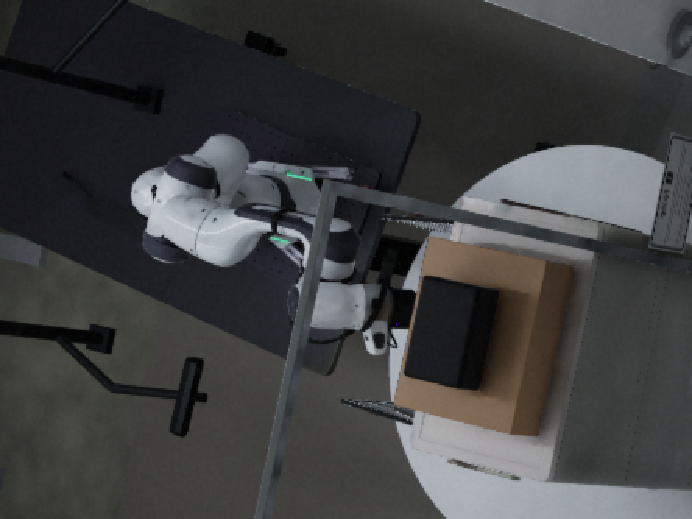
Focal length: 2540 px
> Distance of the surface at (x=214, y=257) relative to the surface at (x=680, y=156)? I need it in feet. Number only.
3.0
> is the black case near (x=437, y=337) behind the surface at (x=564, y=490) depth-wise
Nope
> camera distance: the surface at (x=47, y=52) less than the surface at (x=616, y=271)?
Nope
> camera to the surface at (x=653, y=131) longer than camera to the surface at (x=214, y=257)?
Yep
> Tell me the distance from the camera to the surface at (x=382, y=56). I need it in feet. Number only.
21.7
> Distance of the surface at (x=564, y=490) relative to the black case near (x=437, y=337)? I need it in feet. Number only.
3.5
